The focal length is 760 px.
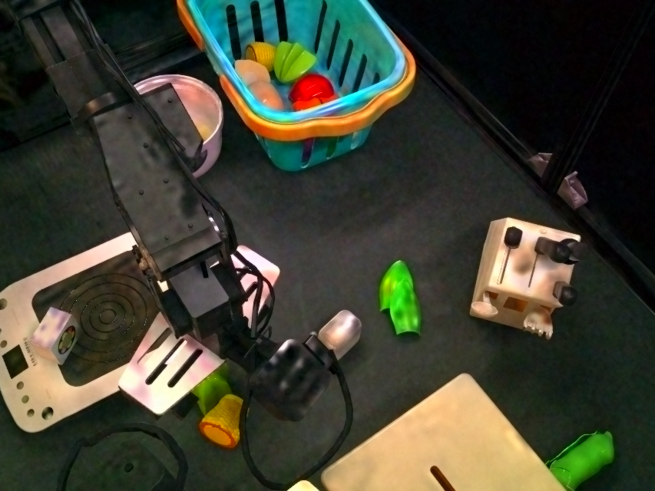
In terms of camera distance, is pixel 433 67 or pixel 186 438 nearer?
pixel 186 438

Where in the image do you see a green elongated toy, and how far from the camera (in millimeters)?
(573, 471), 660 millimeters

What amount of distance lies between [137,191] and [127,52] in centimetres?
52.0

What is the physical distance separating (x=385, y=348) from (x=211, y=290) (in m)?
0.287

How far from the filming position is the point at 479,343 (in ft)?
2.496

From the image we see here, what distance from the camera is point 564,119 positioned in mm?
795

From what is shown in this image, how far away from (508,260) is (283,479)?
0.283 m

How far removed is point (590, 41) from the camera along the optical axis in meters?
0.711

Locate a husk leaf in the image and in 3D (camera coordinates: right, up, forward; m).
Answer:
(405,298), at (0.079, -0.053, 0.764)

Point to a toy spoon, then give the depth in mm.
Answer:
[484,313], 675 mm

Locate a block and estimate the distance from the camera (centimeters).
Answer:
(54, 331), 67.4 centimeters

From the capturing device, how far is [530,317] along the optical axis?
0.698 meters

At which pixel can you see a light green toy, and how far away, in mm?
(292, 61), 907 mm

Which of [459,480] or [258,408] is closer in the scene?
[459,480]

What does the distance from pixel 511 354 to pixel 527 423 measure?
0.071 metres

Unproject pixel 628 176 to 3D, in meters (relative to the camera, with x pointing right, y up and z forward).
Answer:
(0.301, 0.069, 0.754)

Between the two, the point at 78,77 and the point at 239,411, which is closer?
the point at 78,77

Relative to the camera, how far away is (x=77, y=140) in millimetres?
878

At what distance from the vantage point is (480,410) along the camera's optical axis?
2.004 ft

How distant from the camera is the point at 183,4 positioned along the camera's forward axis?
2.717 ft

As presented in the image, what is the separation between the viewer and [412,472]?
583 millimetres

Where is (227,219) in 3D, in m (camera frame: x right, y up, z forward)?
(-0.065, 0.017, 0.490)
